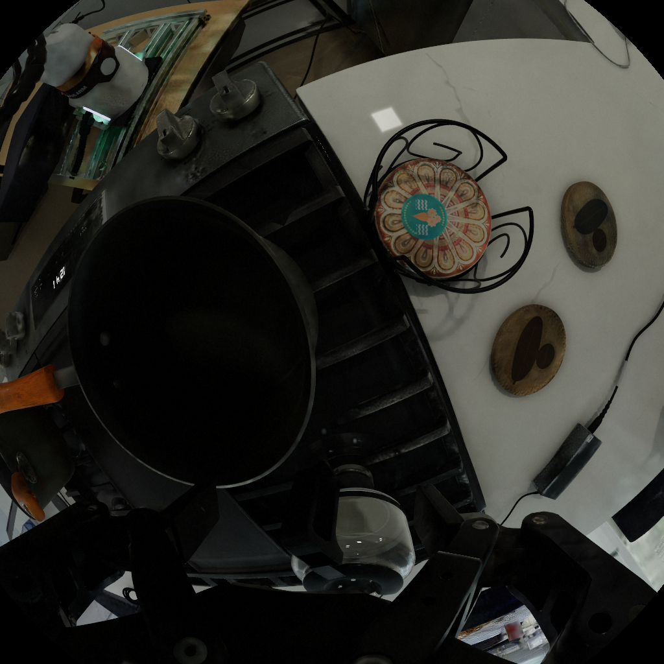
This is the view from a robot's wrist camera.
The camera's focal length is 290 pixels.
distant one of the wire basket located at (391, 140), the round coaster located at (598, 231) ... the round coaster
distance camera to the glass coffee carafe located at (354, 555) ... 19.1 centimeters
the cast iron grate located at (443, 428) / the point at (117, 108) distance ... 74.7 centimeters
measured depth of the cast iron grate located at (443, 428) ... 25.3 centimeters
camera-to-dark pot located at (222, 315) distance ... 23.5 centimeters
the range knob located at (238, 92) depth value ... 18.6 centimeters
